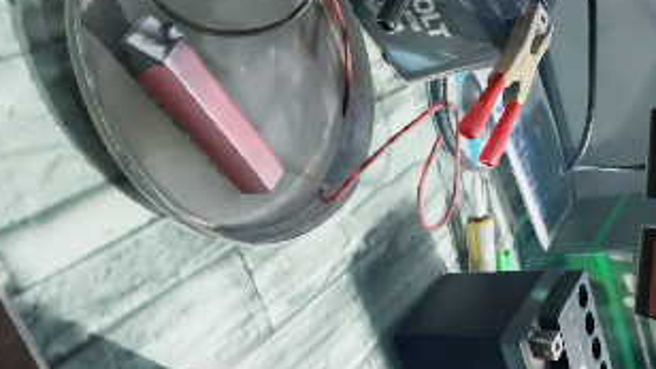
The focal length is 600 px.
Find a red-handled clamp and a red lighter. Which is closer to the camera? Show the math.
Red-handled clamp: pixel (510, 65), depth ≈ 29.7 cm
Red lighter: pixel (179, 94), depth ≈ 23.0 cm
Depths: 23.0 < 29.7
Closer: red lighter
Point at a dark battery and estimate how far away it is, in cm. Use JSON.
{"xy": [476, 359], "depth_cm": 31.9}
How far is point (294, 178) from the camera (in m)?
0.294
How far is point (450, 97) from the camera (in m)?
0.395
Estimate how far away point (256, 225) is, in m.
0.274
